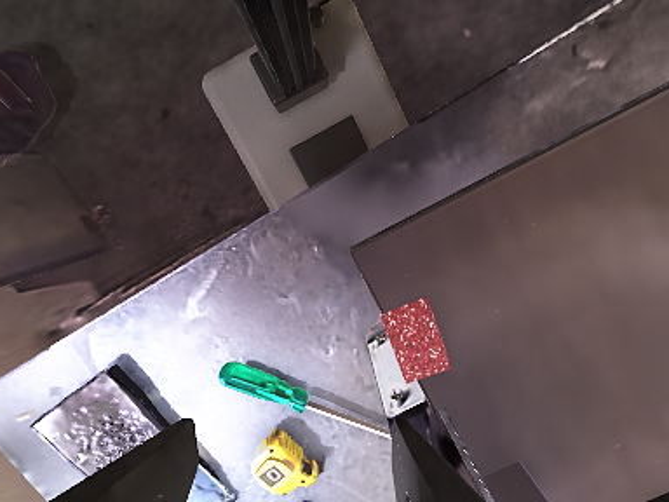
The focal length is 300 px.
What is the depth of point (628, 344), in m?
0.166
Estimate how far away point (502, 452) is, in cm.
17.7
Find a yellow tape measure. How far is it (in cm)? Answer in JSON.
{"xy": [290, 468], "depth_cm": 30.6}
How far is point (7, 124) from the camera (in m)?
0.901
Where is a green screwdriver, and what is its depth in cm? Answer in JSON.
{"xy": [241, 382], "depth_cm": 29.2}
